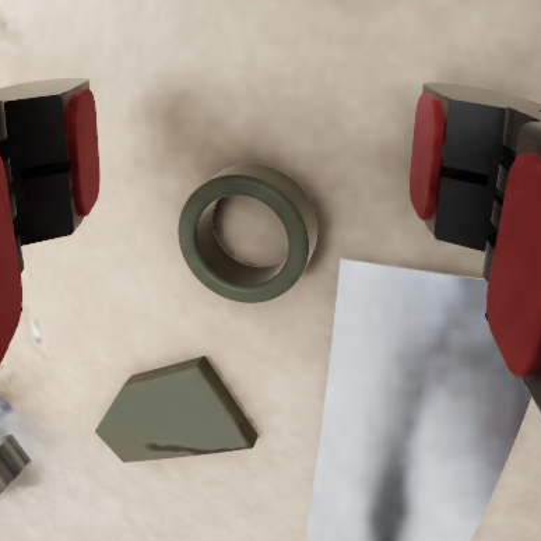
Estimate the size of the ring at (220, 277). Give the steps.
Real size ≈ 5.6 cm
Edges: (200, 282), (297, 184)
Apparent size = √((297 − 200)² + (282 − 184)²) = 138 px
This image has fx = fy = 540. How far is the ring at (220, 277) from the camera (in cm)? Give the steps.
Distance from the camera = focal length × real size / apparent size = 540 × 5.6 / 138 = 21.9 cm
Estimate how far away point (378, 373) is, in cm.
23.3
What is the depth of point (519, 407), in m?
0.22
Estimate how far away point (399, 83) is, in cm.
19.0
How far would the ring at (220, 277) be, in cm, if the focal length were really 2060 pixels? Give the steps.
Distance from the camera = focal length × real size / apparent size = 2060 × 5.6 / 138 = 83.6 cm
